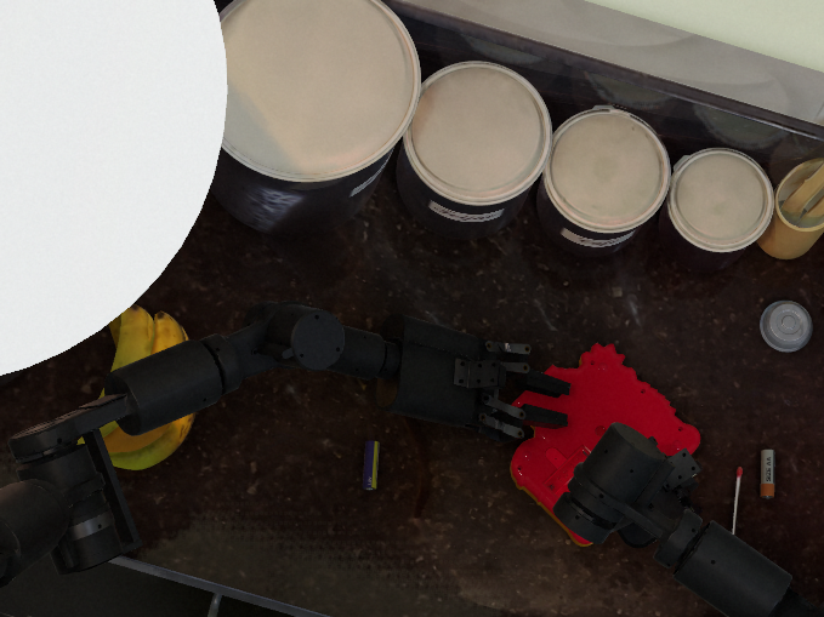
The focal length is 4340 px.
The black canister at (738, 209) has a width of 0.4 feet.
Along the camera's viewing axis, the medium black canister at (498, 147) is 14.3 feet out.
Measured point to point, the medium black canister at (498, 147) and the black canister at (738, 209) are 0.8 feet apart.
